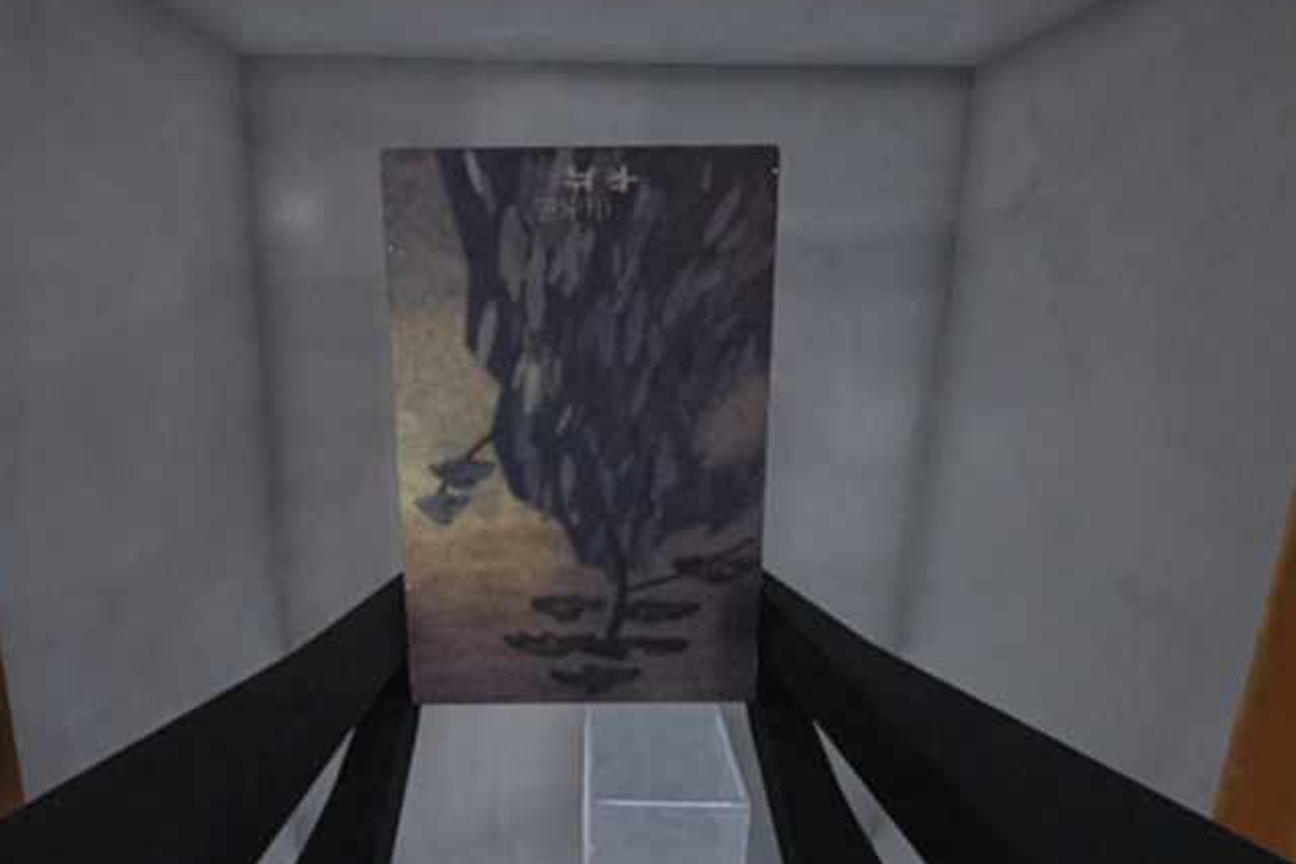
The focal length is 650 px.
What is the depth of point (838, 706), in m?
0.071
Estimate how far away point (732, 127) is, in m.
0.179
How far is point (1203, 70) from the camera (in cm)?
11.1
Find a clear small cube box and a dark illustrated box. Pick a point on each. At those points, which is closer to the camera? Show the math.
Clear small cube box: at (673, 781), depth ≈ 18.1 cm
Dark illustrated box: at (630, 369), depth ≈ 9.1 cm
Comparison: 9.1 < 18.1
Closer to the camera: dark illustrated box
